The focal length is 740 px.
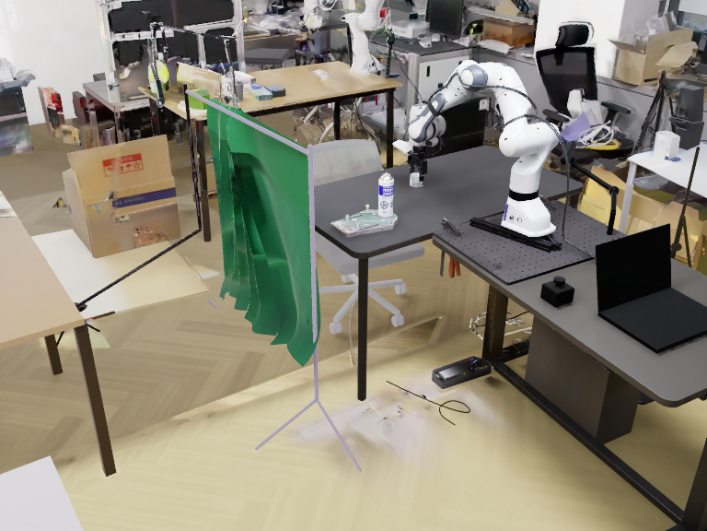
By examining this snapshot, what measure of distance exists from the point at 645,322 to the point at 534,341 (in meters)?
0.823

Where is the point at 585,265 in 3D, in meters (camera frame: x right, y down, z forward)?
(0.859, -0.002, 2.759)

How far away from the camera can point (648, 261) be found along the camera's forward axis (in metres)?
2.505

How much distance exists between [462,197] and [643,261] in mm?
1008

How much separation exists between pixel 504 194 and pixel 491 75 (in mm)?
682

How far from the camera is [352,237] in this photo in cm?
297.1

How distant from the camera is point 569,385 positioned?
3013 mm

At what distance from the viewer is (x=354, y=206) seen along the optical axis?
3.244 m

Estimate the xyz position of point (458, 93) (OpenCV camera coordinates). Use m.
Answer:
(0.429, -0.699, 3.026)

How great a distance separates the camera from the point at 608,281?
243.4 centimetres

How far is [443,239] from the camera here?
115.09 inches

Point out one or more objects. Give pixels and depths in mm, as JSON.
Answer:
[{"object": "emergency stop box", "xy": [557, 291], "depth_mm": 2477}, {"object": "pale green slab", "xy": [353, 224], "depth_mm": 3029}, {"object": "laptop", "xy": [643, 281], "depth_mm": 2511}]

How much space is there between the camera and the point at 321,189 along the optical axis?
11.183 ft

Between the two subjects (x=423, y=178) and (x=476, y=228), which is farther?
(x=423, y=178)

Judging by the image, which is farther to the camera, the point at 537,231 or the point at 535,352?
the point at 535,352

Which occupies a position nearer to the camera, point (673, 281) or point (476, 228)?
point (673, 281)

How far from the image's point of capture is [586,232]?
9.736 feet

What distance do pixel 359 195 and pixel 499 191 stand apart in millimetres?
643
